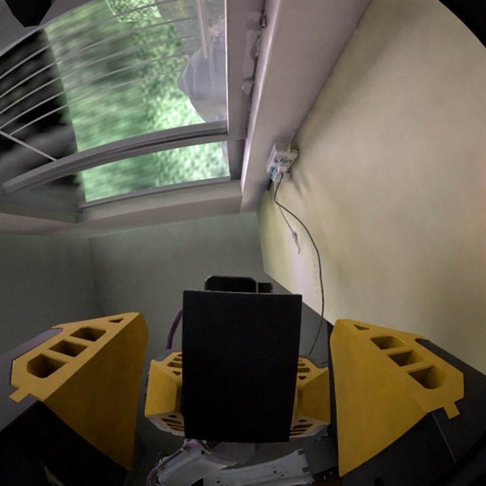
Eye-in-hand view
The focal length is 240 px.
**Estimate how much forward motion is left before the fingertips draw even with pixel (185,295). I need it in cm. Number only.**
0.5

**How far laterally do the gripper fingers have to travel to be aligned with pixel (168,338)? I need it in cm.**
left by 7.4

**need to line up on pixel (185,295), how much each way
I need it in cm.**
left by 2.1, up by 1.2

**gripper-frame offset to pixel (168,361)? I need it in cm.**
left by 4.1, down by 4.3, forward by 1.1

